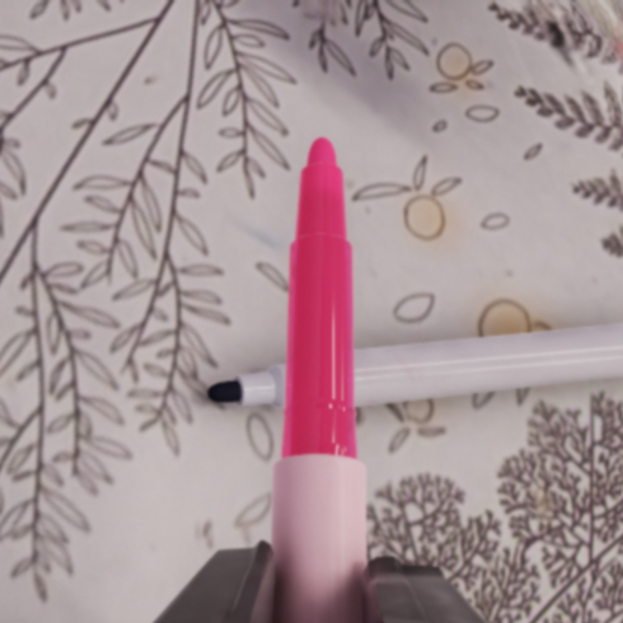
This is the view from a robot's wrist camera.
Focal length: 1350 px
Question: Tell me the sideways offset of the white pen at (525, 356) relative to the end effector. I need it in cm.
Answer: Right by 3.5 cm

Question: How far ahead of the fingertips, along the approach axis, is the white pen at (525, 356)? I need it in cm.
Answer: 7.5 cm

